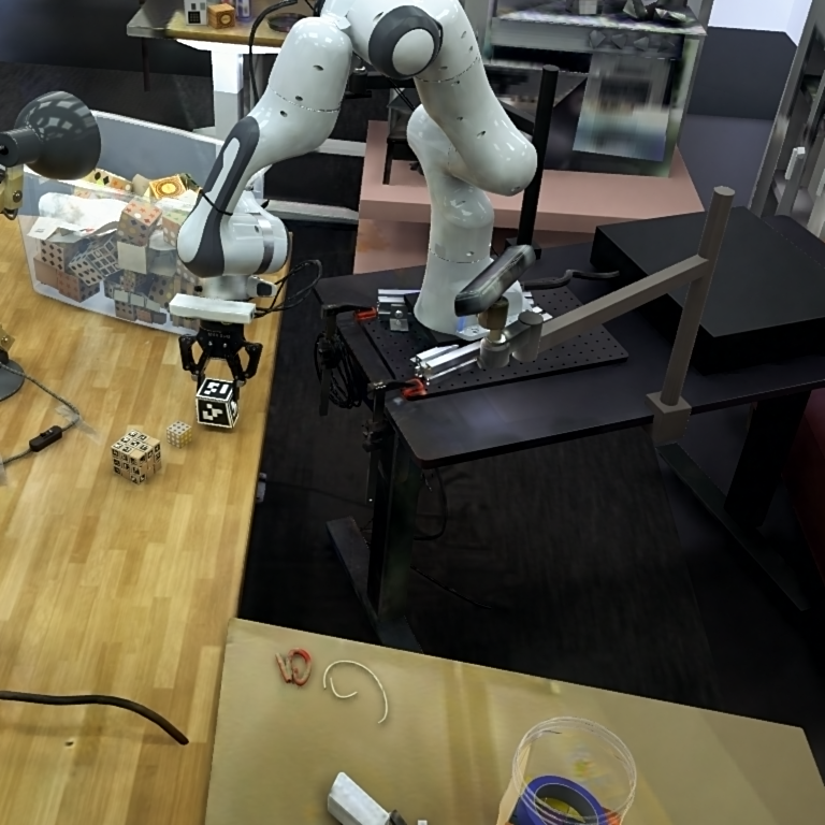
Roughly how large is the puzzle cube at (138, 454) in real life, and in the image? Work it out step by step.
True size ≈ 8.9 cm
Opposite edges: (116, 473), (157, 439)
Apparent size = √((157 − 116)² + (473 − 439)²) = 53 px
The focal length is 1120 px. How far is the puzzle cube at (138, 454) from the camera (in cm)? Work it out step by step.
Depth = focal length × true size ÷ apparent size = 1120 × 8.9 ÷ 53 = 188.1 cm
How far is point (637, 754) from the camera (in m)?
1.457
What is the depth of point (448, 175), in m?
1.914
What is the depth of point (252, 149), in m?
1.627
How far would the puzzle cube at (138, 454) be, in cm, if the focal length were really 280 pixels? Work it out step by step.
Depth = focal length × true size ÷ apparent size = 280 × 8.9 ÷ 53 = 47.0 cm
